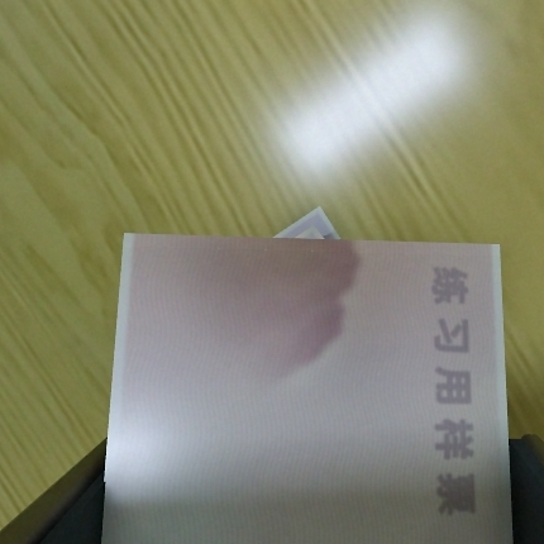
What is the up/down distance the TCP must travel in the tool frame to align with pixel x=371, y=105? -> 9.2 centimetres up relative to the gripper axis.
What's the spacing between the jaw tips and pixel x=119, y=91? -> It's 17.2 centimetres.
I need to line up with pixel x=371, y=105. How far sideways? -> It comes to 1.5 centimetres right.
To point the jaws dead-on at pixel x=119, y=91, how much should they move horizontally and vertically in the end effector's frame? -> It's 8.1 centimetres left and 9.9 centimetres up.
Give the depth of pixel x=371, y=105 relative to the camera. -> It's about 19.1 centimetres away.
